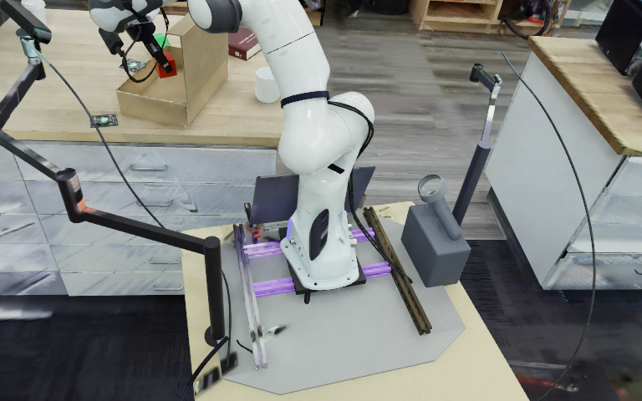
<question>Find out if the white drawer at column 126, row 284 is farther than 0.82 meters from the camera
Return a boolean.</question>
<answer>true</answer>
<question>Find out if the spot at column 237, row 306 is farther than 3 meters from the camera
Return a boolean.</question>
<answer>false</answer>
<question>Find out if the spot at column 437, row 213 is farther than 1.5 meters from the camera
Return a boolean.</question>
<answer>false</answer>
<question>Find out if the spot at column 171, row 18 is farther than 3 meters from the camera
Return a boolean.</question>
<answer>false</answer>
<question>Find out if the spot at column 8, row 320 is farther than 4 meters from the camera
Return a boolean.</question>
<answer>false</answer>
<question>Find out if the spot at column 249, row 139 is farther than 1 meter from the camera
Return a boolean.</question>
<answer>true</answer>
<question>Estimate how far the white drawer at column 126, row 284 lies from the spot at column 249, row 139 in the physical scene. Measure in metres. Round it.</question>
<answer>0.8</answer>
